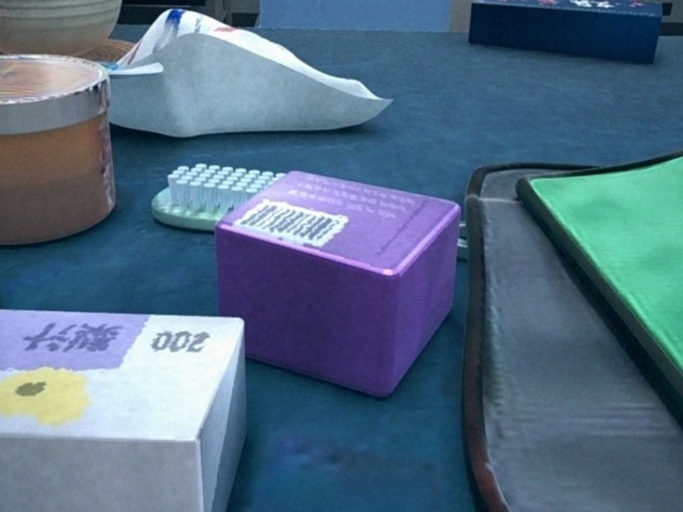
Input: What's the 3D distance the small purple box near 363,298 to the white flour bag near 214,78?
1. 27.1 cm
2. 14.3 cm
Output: 1
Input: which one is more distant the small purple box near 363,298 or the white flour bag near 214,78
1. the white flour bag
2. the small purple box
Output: 1
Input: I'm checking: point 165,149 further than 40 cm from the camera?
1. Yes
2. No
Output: 1
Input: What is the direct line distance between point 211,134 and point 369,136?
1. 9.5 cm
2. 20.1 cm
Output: 1
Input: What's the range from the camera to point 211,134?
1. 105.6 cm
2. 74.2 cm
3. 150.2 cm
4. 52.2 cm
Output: 4
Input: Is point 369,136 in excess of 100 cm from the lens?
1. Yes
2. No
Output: 2
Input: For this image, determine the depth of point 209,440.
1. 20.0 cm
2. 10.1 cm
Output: 1
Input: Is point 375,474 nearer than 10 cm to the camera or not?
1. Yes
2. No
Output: 2
